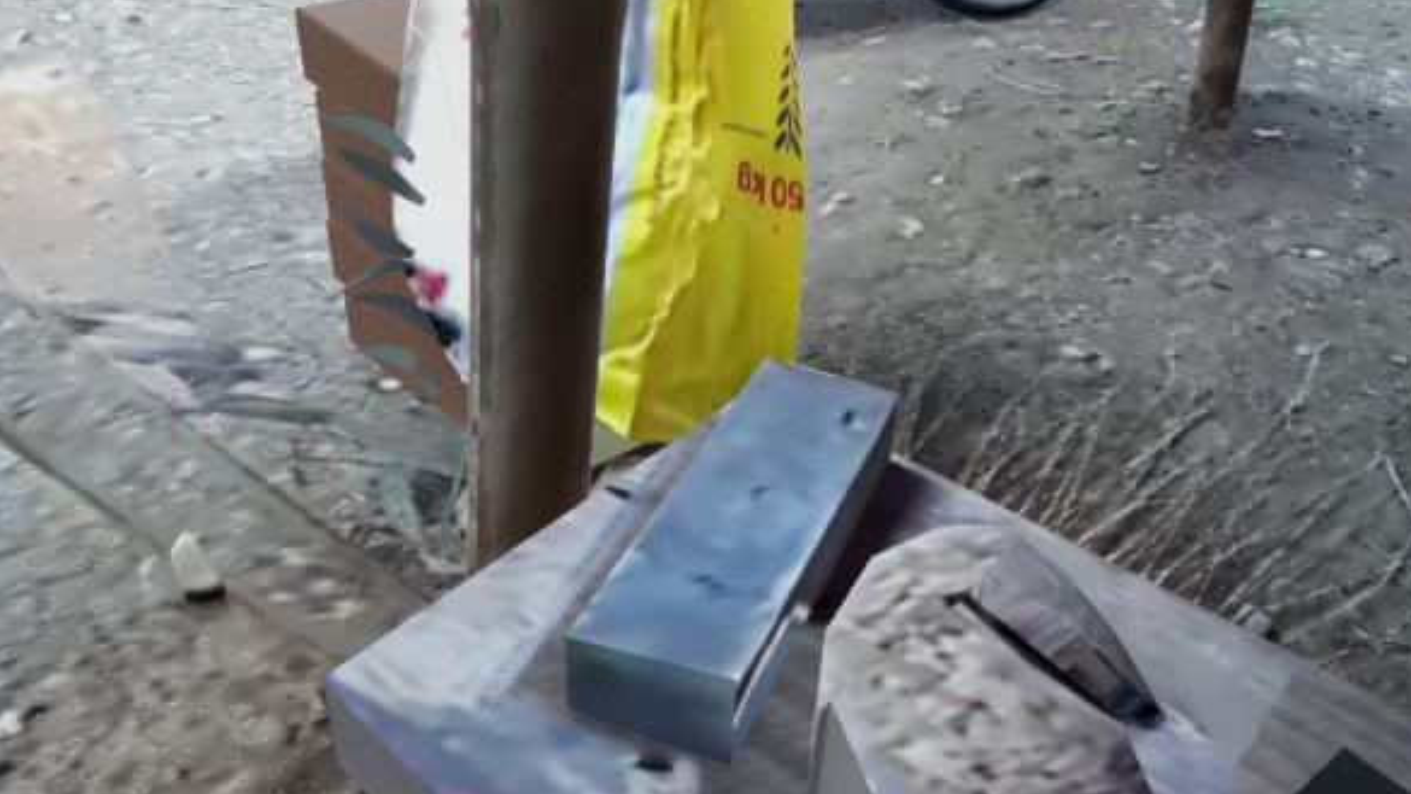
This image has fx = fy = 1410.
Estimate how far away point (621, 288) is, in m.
1.004
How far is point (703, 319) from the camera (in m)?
1.068
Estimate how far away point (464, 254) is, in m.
1.015
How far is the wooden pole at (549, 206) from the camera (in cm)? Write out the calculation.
Real span ≈ 6.7 cm
Edges: (470, 204), (609, 209)
Apparent span = sqrt((609 - 470)^2 + (209 - 204)^2) = 139 px
Depth = focal length * real span / apparent span = 1410 * 6.7 / 139 = 68.0 cm
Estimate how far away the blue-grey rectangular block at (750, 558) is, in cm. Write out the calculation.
Real span ≈ 4.8 cm
Edges: (656, 510), (819, 594)
Apparent span = sqrt((819 - 656)^2 + (594 - 510)^2) = 183 px
Depth = focal length * real span / apparent span = 1410 * 4.8 / 183 = 37.0 cm
